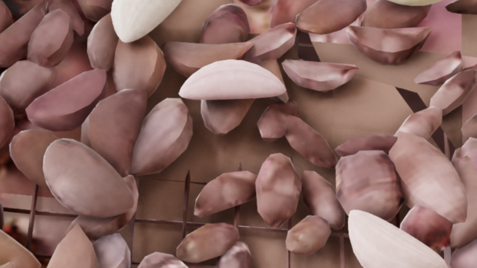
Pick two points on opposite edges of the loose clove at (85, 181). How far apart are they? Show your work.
True size ≈ 1.4 cm
Edge pixels: (62, 205), (106, 161)
Size in the image = √((106 - 62)² + (205 - 161)²) = 62 px
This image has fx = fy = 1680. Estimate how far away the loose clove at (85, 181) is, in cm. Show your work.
Depth = focal length × true size / size in the image = 1680 × 1.4 / 62 = 37.9 cm
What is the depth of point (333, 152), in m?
0.39
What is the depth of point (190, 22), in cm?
41.5
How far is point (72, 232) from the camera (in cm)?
35.9
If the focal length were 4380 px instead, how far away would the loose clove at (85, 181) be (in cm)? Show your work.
Depth = focal length × true size / size in the image = 4380 × 1.4 / 62 = 98.9 cm
